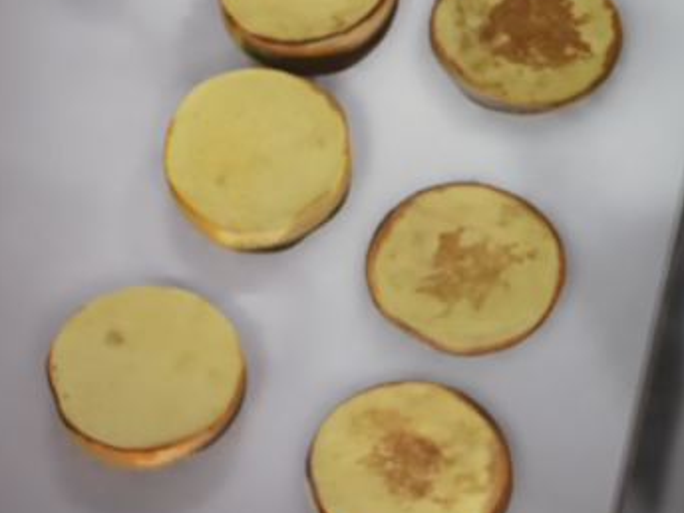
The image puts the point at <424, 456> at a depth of 1.38 m.
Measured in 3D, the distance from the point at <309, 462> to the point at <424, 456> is 0.05 m.
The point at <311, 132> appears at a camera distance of 1.45 m.
